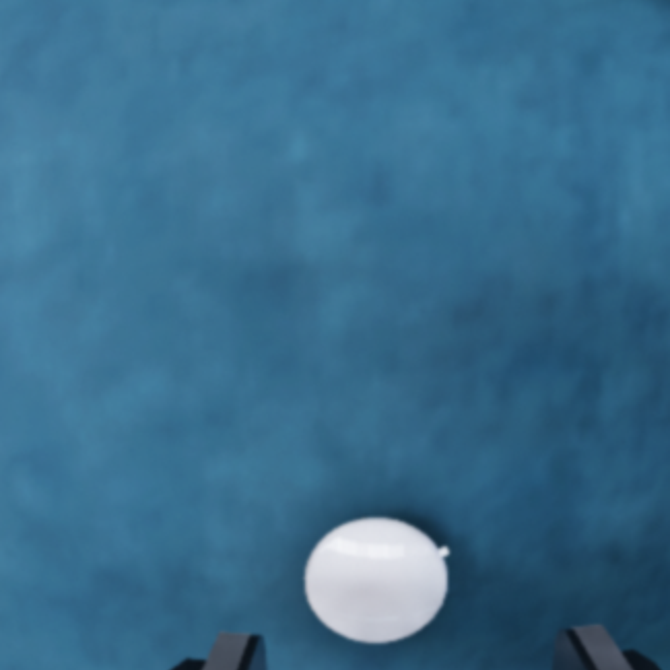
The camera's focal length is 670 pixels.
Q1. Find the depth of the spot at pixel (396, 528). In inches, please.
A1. 5 in

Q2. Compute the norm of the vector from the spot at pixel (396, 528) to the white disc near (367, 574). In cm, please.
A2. 1 cm

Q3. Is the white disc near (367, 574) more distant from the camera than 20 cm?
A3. No

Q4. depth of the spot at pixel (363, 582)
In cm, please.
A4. 13 cm

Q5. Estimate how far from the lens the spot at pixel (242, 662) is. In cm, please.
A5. 9 cm

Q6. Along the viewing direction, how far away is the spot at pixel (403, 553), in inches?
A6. 5 in

